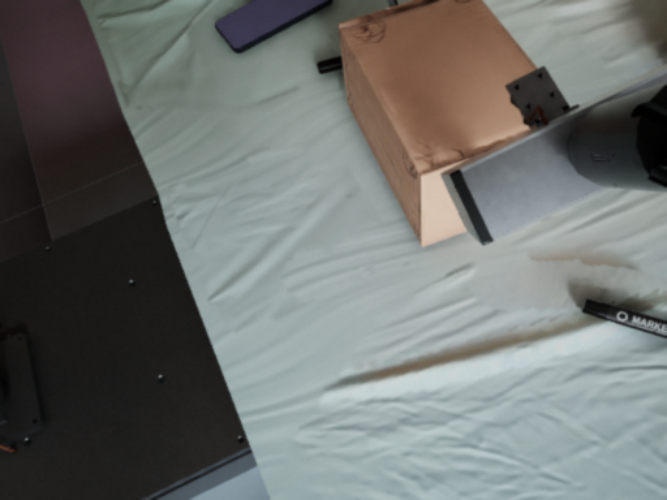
depth from camera for the spot at (x=159, y=352)
Measure in centimetres. Answer in a sentence.
The spot at (x=159, y=352) lies at roughly 91.9 cm from the camera.
Which is farther away in this picture, the black marker pen at (x=640, y=320) or the spot at (x=328, y=156)? Answer in a sentence.
Of the black marker pen at (x=640, y=320) and the spot at (x=328, y=156), the camera is farther from the spot at (x=328, y=156).
If I drew a straight line from the spot at (x=249, y=404) to the black marker pen at (x=640, y=320), how long would it be? Measure in centimetres. Answer in a sentence.
As the crow flies, the spot at (x=249, y=404) to the black marker pen at (x=640, y=320) is 34.3 cm.
Find the depth of the spot at (x=249, y=404). Measure in centimetres. Answer in a sentence.
Looking through the camera, the spot at (x=249, y=404) is about 49.9 cm away.
I'm checking: the spot at (x=156, y=340) further than 200 cm from the camera? Answer yes or no.
No
how far away is the spot at (x=24, y=468) from the spot at (x=328, y=156)
Measure in centimetres. Answer in a sentence.
The spot at (x=24, y=468) lies at a distance from the spot at (x=328, y=156) of about 67.2 cm.
